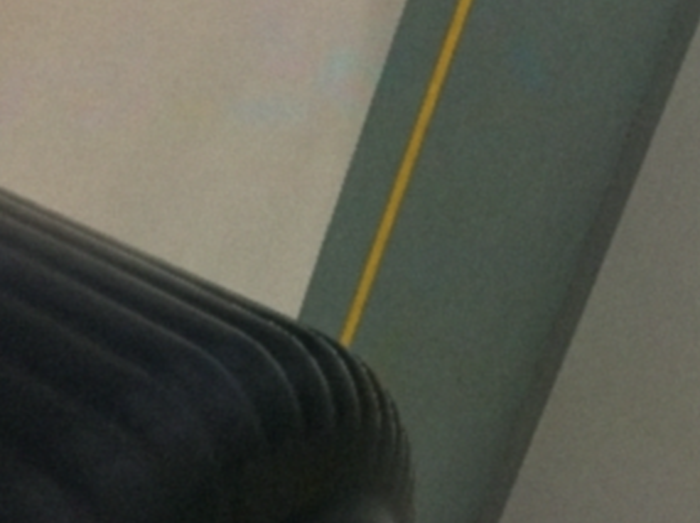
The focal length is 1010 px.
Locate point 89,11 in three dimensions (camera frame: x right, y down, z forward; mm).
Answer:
(-80, -77, 308)

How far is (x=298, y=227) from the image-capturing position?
0.469 metres

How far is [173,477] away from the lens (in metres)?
0.069

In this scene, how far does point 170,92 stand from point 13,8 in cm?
8.0

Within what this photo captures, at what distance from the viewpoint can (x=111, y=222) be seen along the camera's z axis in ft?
1.162

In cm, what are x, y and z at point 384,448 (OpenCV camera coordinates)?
(0.3, 1.8, 9.7)

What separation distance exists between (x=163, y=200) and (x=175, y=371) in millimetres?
308

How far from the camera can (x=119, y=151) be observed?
0.344 m

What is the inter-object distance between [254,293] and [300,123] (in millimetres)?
80

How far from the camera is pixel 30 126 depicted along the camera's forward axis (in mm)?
305

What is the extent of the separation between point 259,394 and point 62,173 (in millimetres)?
264

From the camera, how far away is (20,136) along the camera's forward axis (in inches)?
11.93

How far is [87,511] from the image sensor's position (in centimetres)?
6.4

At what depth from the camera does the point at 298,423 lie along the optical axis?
81 mm

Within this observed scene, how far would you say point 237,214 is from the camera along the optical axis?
421 millimetres

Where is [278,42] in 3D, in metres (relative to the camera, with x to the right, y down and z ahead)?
(-0.028, -0.087, 0.401)
